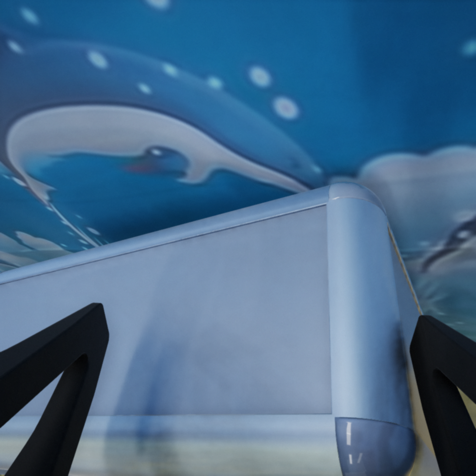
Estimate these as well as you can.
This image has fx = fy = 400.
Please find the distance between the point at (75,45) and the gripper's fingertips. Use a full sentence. Distance from the claw tips to the point at (75,45) is estimated at 11.8 cm.
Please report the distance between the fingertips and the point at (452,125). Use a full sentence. The point at (452,125) is located 9.2 cm from the end effector's fingertips.
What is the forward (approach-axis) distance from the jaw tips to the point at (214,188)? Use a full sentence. For the fingertips to be even with the point at (214,188), the arm must advance 10.2 cm.
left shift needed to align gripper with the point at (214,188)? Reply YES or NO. YES
